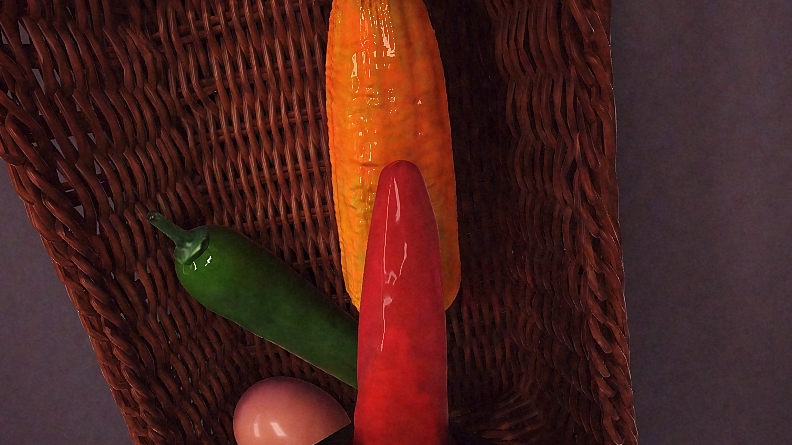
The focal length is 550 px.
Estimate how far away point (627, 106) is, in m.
0.237
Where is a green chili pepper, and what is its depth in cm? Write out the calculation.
Location: (251, 303)
Edges: (238, 324), (278, 258)
Span in pixels = √((278 - 238)² + (324 - 258)²) = 77 px
True span ≈ 3.1 cm
Depth = focal length · true span / span in pixels = 550 · 3.1 / 77 = 22.1 cm
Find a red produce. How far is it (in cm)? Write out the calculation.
Location: (391, 385)
Edges: (359, 316), (445, 316)
Span in pixels = 445 - 359 = 86 px
True span ≈ 2.6 cm
Depth = focal length · true span / span in pixels = 550 · 2.6 / 86 = 16.6 cm
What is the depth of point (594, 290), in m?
0.193
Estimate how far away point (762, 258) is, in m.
0.261
